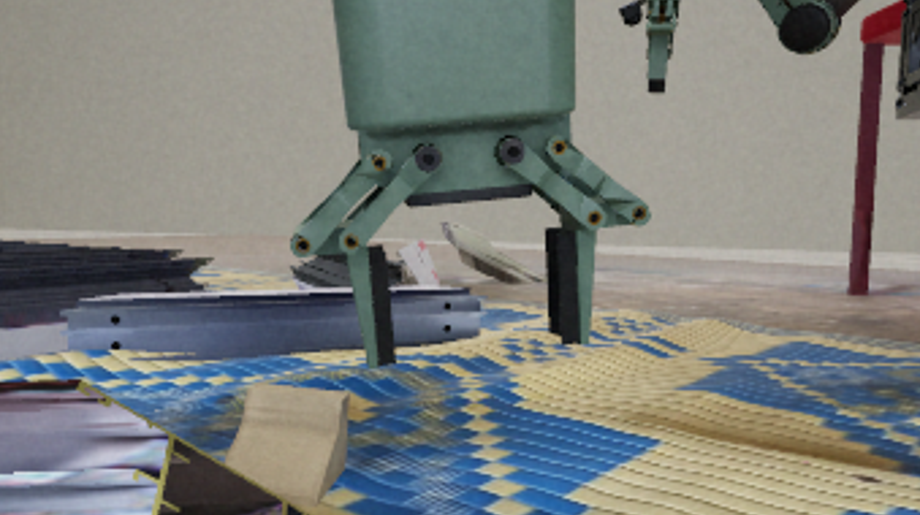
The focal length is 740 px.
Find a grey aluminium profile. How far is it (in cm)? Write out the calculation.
Position in the image: (289, 315)
Edge pixels: (210, 293), (212, 360)
Apparent span = √((212 − 210)² + (360 − 293)²) = 67 px
Actual span ≈ 6.0 cm
Depth = focal length × actual span ÷ apparent span = 740 × 6.0 ÷ 67 = 66.3 cm
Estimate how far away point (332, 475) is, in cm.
34.3
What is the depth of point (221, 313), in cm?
64.3
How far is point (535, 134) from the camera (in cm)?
30.5
